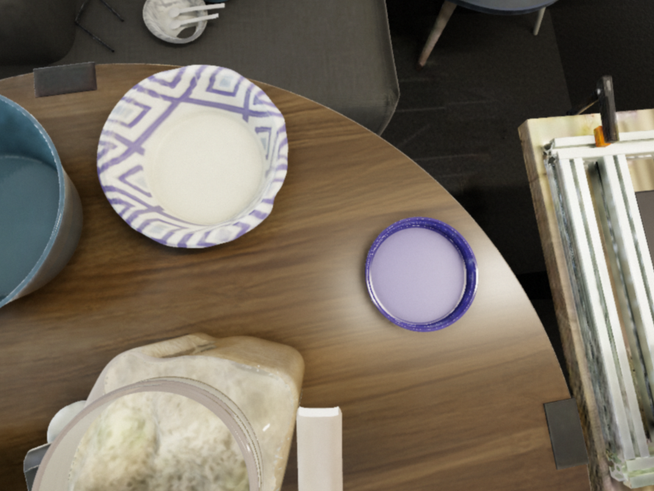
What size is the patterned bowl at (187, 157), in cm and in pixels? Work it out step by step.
Actual size ≈ 14.5 cm
Edge pixels: (97, 156), (287, 156)
Size in the image = 287 - 97 = 190 px
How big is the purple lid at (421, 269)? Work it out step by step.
Actual size ≈ 9.5 cm
Edge pixels: (421, 217), (421, 331)
Size in the image = 331 - 217 = 114 px
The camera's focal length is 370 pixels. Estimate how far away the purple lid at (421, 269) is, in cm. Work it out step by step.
Distance from the camera = focal length · actual size / size in the image = 370 · 9.5 / 114 = 30.8 cm
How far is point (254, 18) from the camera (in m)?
1.058
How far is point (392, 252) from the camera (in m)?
0.318
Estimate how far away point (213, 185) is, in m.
0.320
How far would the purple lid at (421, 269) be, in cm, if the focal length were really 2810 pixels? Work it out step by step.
Distance from the camera = focal length · actual size / size in the image = 2810 · 9.5 / 114 = 234.2 cm
